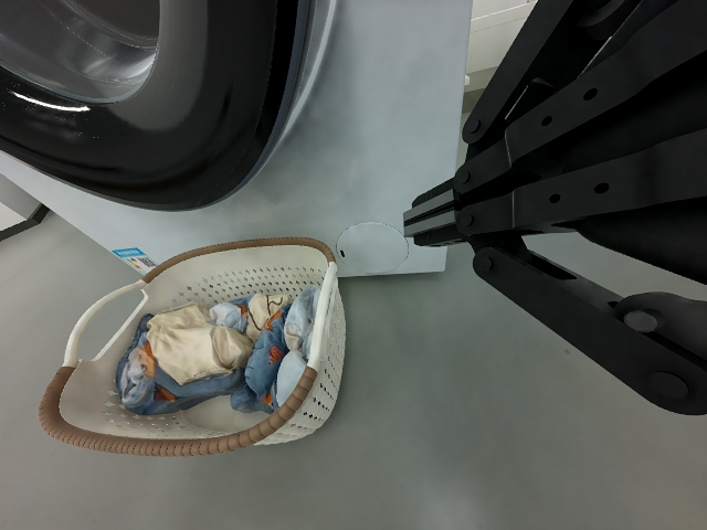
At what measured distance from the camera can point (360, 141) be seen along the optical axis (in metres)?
0.232

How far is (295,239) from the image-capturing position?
30.5 cm

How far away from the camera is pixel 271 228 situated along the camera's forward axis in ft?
1.096

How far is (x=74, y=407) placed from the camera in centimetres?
22.8

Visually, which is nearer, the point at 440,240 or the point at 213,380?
the point at 440,240

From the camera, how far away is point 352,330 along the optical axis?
367 mm

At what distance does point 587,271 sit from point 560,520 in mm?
314

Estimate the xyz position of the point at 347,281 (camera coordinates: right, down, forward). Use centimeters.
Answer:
(-1.2, 3.1, 44.1)

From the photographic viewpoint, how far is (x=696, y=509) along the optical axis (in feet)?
0.619

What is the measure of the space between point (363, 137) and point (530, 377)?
1.098 feet

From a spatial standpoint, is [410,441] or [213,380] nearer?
[410,441]

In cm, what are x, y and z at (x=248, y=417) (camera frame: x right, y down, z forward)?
(-14.3, 20.8, 30.9)

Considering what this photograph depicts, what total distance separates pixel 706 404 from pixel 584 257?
0.440 metres

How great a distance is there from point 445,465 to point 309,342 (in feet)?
0.636

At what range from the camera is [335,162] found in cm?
25.1

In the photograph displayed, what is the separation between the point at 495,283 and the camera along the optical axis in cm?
8.2

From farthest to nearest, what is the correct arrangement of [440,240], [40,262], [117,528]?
[40,262] → [117,528] → [440,240]
